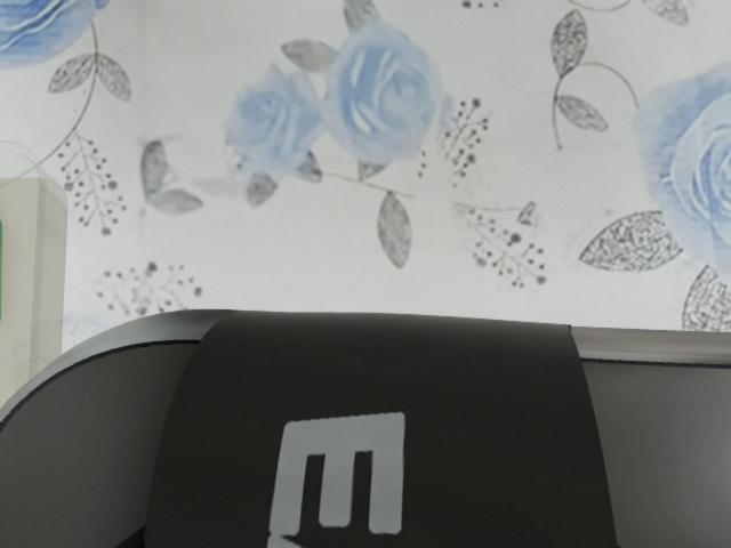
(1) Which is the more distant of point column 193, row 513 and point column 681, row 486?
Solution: Point column 681, row 486.
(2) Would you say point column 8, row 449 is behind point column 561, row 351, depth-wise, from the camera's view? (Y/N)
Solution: Y.
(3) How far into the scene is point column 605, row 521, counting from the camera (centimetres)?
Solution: 7.3 cm.
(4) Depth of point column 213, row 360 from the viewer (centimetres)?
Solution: 10.9 cm.
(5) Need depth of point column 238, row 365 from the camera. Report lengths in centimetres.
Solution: 10.7 cm.
